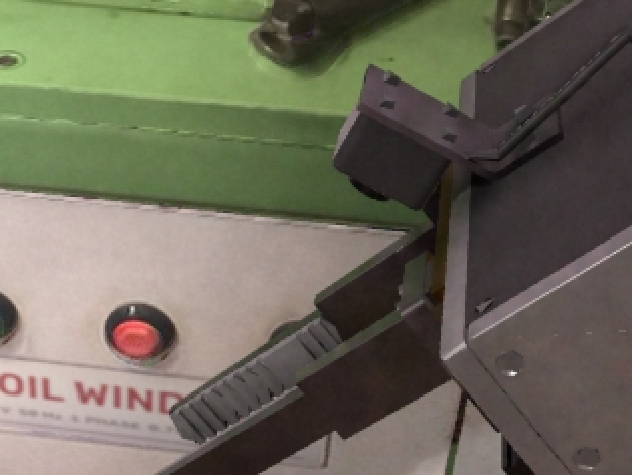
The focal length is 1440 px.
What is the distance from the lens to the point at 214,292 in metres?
0.653

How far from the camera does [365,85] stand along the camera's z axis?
0.335m

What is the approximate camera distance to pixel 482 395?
0.276 meters

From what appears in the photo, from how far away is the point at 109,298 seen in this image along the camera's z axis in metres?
0.660

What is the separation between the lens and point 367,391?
0.344 meters

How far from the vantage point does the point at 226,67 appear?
60.4cm

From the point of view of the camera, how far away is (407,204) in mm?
336

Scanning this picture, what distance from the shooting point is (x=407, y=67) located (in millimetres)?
613

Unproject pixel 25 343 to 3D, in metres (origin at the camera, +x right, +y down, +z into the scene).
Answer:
(-0.139, 0.050, 0.682)

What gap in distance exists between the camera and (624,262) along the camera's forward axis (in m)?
0.261
